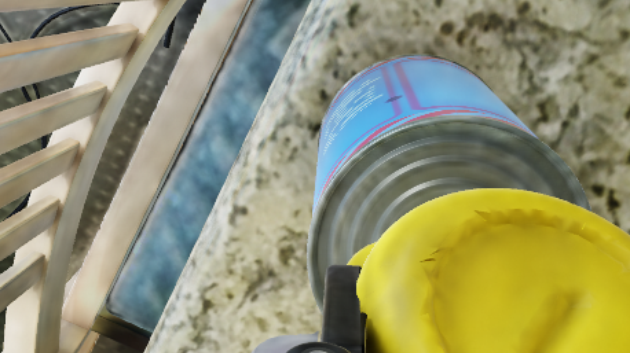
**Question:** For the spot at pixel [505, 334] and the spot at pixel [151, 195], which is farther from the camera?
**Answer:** The farther one is the spot at pixel [151, 195].

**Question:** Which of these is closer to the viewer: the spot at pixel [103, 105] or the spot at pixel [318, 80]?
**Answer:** It looks like the spot at pixel [318, 80] is nearer.

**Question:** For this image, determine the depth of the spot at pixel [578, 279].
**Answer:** I'd estimate 14.2 centimeters.

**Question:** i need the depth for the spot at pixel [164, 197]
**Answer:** Approximately 69.4 centimeters.

